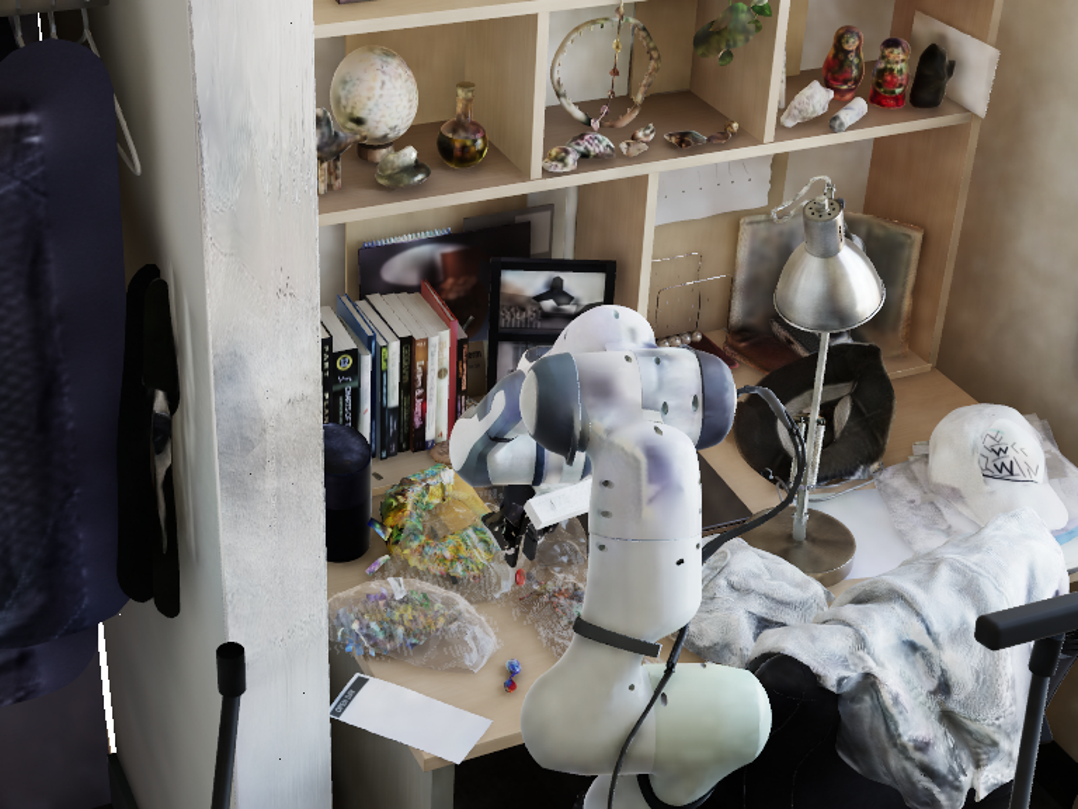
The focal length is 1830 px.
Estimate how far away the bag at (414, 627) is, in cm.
250.0
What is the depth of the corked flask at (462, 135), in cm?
260.8
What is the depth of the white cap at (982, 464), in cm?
279.2
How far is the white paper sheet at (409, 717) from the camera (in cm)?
251.9
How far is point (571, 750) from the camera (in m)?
1.805
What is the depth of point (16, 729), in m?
3.078
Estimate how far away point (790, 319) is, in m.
2.450
